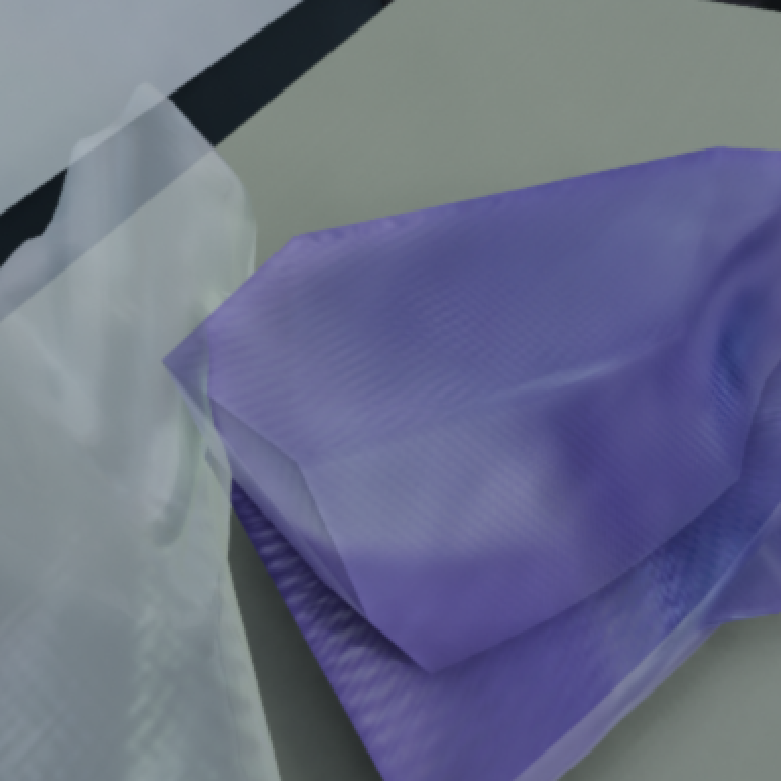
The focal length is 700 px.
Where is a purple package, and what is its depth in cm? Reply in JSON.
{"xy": [588, 497], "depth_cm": 11.2}
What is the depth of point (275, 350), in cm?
11.2
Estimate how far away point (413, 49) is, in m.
0.30
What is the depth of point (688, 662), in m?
0.14
